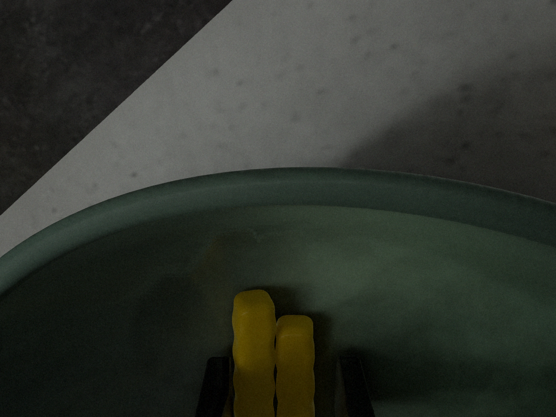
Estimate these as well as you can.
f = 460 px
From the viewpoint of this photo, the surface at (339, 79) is 0.13m away.
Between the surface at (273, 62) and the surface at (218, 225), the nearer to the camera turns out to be the surface at (218, 225).
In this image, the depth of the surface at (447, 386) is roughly 0.14m.
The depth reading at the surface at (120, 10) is 1.05m.
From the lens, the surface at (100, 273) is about 0.09m away.
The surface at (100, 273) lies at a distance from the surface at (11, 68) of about 1.30m.
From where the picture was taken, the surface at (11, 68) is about 1.16m away.
